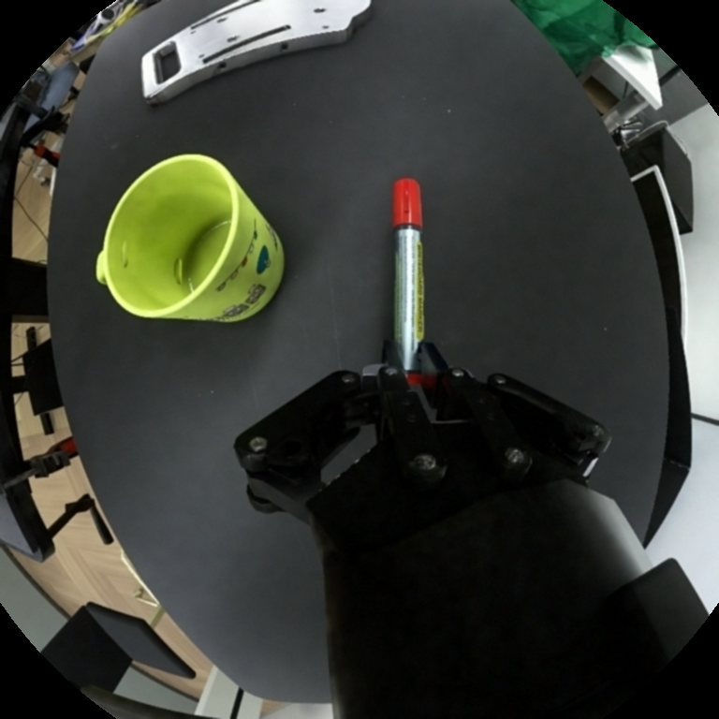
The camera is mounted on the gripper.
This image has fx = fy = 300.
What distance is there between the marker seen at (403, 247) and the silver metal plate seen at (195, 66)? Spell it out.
Three hundred six millimetres.
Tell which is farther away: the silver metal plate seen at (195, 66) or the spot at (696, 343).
The spot at (696, 343).
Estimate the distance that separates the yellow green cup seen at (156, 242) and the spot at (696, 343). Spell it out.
One thousand two hundred nineteen millimetres.
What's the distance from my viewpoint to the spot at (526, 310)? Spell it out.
Two hundred thirteen millimetres.
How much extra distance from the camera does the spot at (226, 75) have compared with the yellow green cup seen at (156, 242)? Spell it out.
Thirty-two millimetres.
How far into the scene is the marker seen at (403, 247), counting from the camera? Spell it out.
One hundred sixty-one millimetres.
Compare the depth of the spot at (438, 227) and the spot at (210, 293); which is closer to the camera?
The spot at (210, 293).
